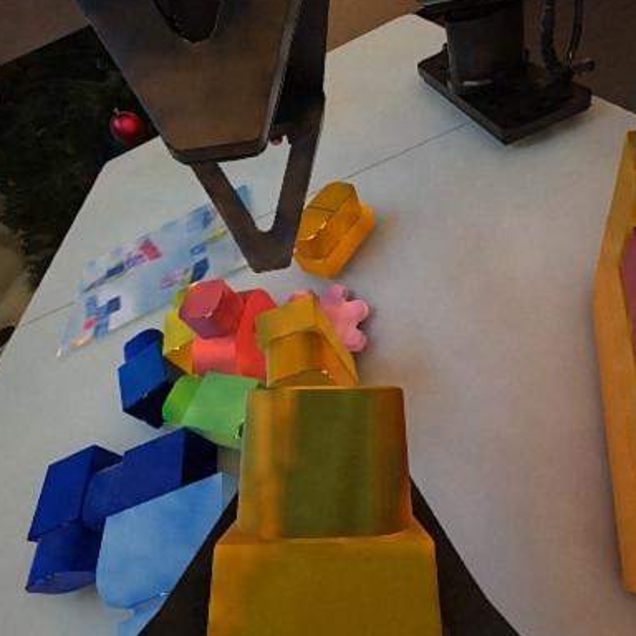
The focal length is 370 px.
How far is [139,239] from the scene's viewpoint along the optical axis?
0.422 m

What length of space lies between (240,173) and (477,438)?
382 mm

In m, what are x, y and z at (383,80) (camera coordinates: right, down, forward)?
(0.083, -0.303, 0.437)

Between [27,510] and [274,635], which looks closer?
[274,635]

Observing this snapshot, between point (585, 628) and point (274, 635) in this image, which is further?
point (585, 628)

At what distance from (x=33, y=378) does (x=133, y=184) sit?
32.1cm

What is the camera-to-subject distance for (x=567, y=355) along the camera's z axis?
0.584ft

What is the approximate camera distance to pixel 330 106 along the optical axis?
449 millimetres

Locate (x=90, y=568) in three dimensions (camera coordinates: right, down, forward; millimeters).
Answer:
(-108, 117, 197)

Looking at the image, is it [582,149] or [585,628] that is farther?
[582,149]

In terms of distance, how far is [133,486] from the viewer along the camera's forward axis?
19.7cm

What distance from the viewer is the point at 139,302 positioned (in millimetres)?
346

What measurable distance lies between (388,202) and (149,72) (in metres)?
0.267

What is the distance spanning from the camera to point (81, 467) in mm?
217

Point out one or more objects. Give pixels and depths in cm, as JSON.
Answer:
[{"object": "yellow-orange block", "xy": [337, 476], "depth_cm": 5.8}, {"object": "dark blue block", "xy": [57, 520], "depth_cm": 20.3}]

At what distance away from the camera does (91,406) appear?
292mm

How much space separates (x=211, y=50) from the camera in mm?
49

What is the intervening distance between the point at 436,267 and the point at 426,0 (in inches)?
8.61
